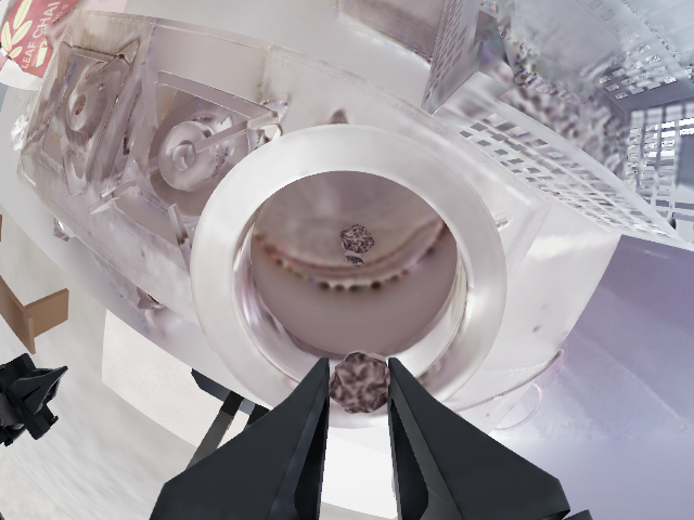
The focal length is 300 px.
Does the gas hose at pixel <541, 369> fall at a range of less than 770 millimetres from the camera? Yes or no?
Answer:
Yes.
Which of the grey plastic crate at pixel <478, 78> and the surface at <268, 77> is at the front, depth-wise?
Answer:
The grey plastic crate at pixel <478, 78>.
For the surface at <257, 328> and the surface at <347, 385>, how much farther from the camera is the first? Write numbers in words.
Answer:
One hundred five millimetres.
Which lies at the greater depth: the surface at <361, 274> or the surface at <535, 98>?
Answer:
The surface at <535, 98>.
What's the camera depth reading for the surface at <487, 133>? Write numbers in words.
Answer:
Two hundred seventy-four millimetres.
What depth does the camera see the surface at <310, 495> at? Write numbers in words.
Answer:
Seventy millimetres.
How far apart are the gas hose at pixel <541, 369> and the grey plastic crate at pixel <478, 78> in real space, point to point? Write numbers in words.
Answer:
Four hundred seventy-four millimetres.
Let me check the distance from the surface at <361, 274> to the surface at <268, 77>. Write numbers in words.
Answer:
Two hundred eleven millimetres.
